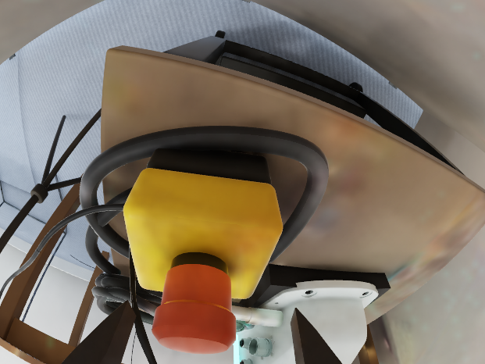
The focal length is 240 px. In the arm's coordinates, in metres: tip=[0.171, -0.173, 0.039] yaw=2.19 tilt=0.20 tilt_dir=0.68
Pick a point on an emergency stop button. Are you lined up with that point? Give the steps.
Emergency stop button: pixel (190, 224)
Spot straight below the gripper: (206, 289)
Offset right in the image ≈ -0.003 m
Offset up in the image ≈ 0.042 m
Image right, in the arm's axes = (cos(yaw), sin(yaw)) = (cos(2.19), sin(2.19)) = (-0.580, 0.814)
Image up, in the arm's axes = (-sin(yaw), cos(yaw)) = (-0.814, -0.580)
Move = offset right * image right + offset up * image up = -0.003 * (-0.580, 0.814) + 0.042 * (-0.814, -0.580) = (-0.032, -0.027) m
Goal = tip + move = (0.171, -0.173) + (-0.032, -0.027) = (0.139, -0.200) m
Length of the move = sqrt((-0.032)^2 + (-0.027)^2) = 0.042 m
Lined up (within 0.02 m)? 0.042 >= 0.02, so no
